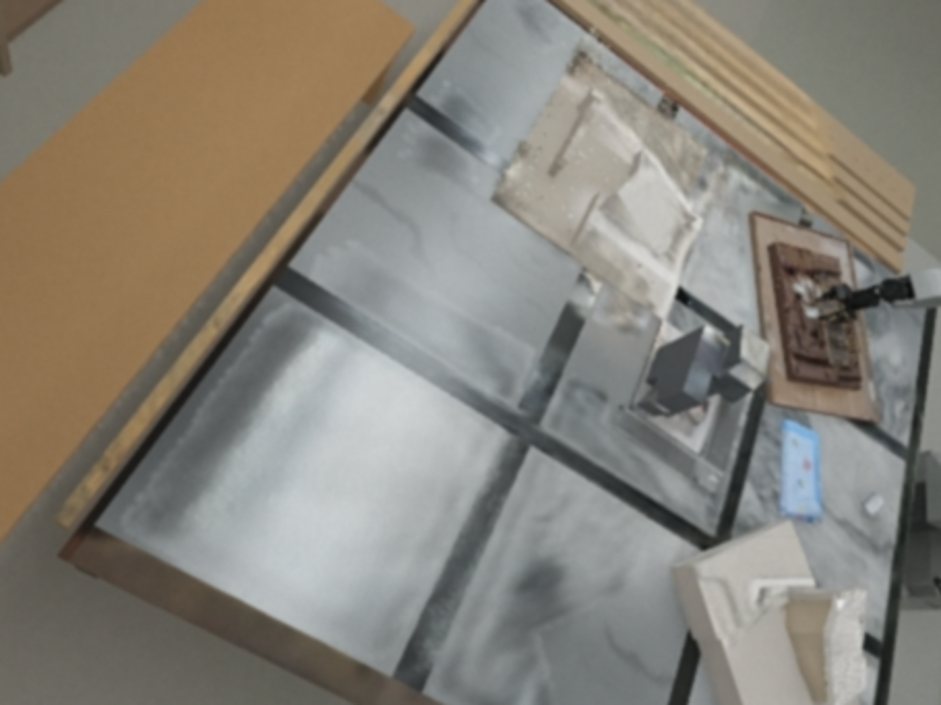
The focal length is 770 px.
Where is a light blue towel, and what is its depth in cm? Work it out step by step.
Position in the image: (805, 482)
Opposite edges: (800, 423), (800, 520)
Apparent size = 520 − 423 = 97 px
Real size ≈ 26.5 cm
Depth = focal length × real size ÷ apparent size = 770 × 26.5 ÷ 97 = 210.4 cm
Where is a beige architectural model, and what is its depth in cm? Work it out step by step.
Position in the image: (801, 691)
Opposite edges: (709, 679), (864, 631)
Apparent size = √((864 − 709)² + (679 − 631)²) = 162 px
Real size ≈ 37.4 cm
Depth = focal length × real size ÷ apparent size = 770 × 37.4 ÷ 162 = 177.8 cm
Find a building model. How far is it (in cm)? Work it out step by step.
Position in the image: (675, 375)
Opposite edges: (662, 460), (726, 333)
Apparent size = √((726 − 662)² + (460 − 333)²) = 142 px
Real size ≈ 37.6 cm
Depth = focal length × real size ÷ apparent size = 770 × 37.6 ÷ 142 = 203.9 cm
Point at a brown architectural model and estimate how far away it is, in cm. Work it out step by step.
Position in the image: (809, 338)
Opposite edges: (807, 250), (827, 386)
Apparent size = √((827 − 807)² + (386 − 250)²) = 137 px
Real size ≈ 43.6 cm
Depth = focal length × real size ÷ apparent size = 770 × 43.6 ÷ 137 = 245.1 cm
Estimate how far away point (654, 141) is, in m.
2.333
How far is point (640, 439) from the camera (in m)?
1.924
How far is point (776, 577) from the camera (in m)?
1.864
